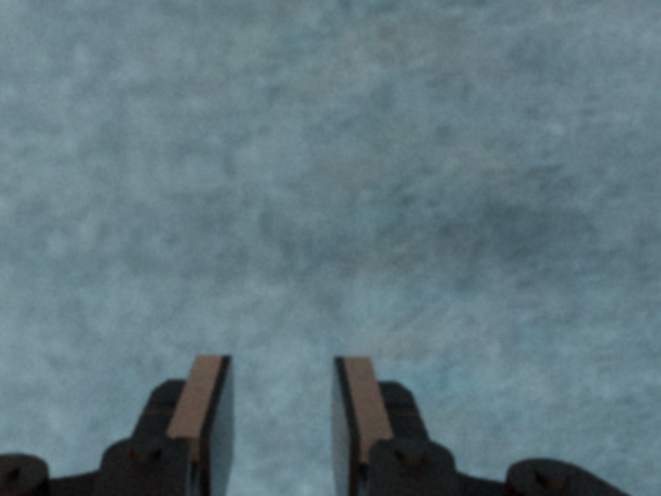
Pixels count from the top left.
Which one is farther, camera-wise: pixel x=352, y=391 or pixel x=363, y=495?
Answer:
Pixel x=352, y=391.
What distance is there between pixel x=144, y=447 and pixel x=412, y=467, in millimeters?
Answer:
37 mm.
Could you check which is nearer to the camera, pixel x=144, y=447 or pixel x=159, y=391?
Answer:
Pixel x=144, y=447.
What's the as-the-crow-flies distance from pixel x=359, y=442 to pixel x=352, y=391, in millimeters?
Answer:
17 mm.
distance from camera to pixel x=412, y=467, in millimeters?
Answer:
113 mm.
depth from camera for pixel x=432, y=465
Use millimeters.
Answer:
114 mm.
